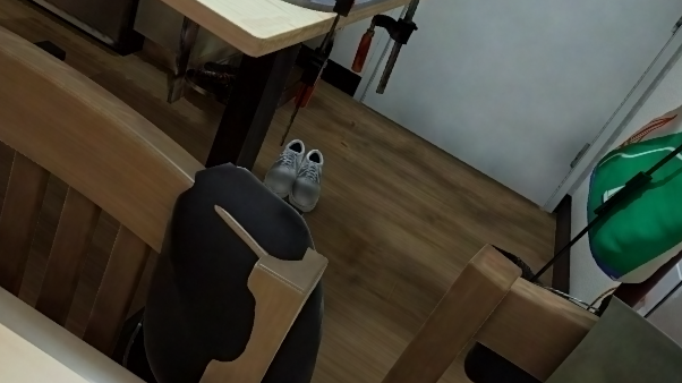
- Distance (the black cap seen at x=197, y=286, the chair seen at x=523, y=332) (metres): 0.23
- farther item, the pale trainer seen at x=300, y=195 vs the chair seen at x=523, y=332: pale trainer
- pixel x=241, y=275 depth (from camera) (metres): 0.33
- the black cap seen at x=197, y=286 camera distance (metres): 0.34
